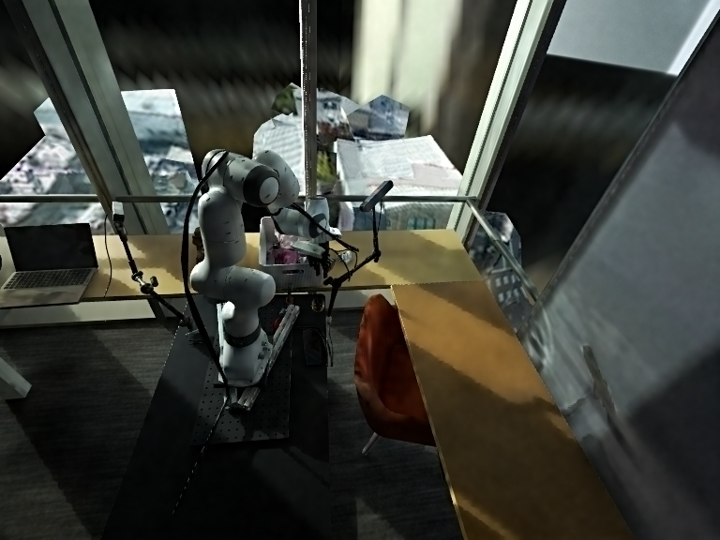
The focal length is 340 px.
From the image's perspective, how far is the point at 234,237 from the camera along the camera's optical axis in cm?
89.7

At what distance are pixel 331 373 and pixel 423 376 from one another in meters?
0.945

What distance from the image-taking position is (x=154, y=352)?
215.6 centimetres

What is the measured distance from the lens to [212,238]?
87.7 centimetres

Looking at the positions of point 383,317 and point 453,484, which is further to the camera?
point 383,317

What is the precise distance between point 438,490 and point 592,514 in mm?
832

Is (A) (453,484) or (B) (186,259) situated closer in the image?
(B) (186,259)

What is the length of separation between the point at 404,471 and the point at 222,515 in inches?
42.47

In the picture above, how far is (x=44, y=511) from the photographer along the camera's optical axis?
5.005 feet

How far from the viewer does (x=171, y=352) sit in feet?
4.299

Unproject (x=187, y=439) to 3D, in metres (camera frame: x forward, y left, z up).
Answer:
(1.092, 0.548, -0.537)

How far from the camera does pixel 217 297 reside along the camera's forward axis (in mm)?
1023

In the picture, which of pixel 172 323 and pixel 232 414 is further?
pixel 172 323

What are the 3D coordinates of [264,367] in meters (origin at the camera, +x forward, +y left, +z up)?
(1.211, 0.335, -0.341)

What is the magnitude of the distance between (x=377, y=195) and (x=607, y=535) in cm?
124.8

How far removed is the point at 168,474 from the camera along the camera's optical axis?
1.016 metres

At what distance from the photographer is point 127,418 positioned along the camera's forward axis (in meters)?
1.847

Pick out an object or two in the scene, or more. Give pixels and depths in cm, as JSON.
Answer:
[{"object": "laptop", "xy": [71, 267], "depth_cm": 158.8}]
